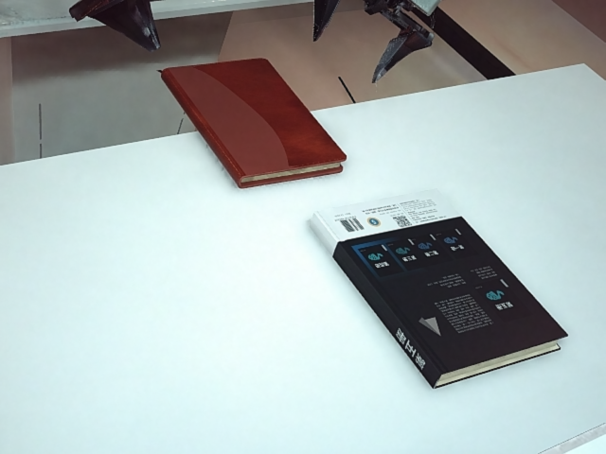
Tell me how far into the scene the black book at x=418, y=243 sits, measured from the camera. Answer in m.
1.20 m
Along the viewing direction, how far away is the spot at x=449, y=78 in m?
3.08 m
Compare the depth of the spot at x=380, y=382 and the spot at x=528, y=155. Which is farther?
the spot at x=528, y=155
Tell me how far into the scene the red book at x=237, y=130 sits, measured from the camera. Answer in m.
1.28 m
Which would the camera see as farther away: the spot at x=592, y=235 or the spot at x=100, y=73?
the spot at x=100, y=73
